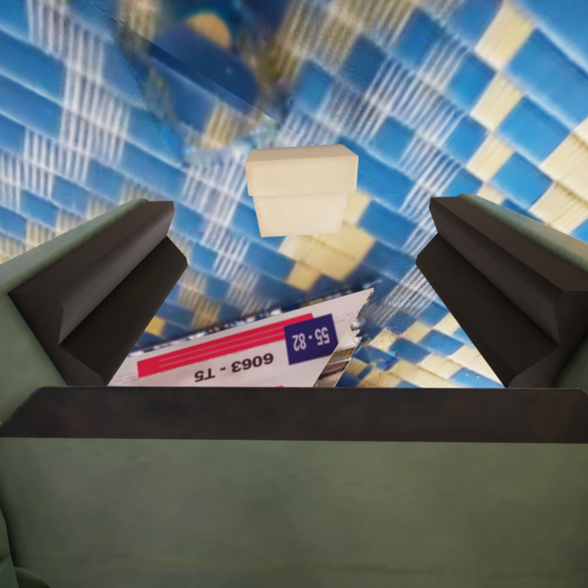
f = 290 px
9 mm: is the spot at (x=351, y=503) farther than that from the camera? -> Yes.
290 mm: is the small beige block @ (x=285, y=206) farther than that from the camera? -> No.
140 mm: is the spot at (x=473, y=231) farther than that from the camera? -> No.
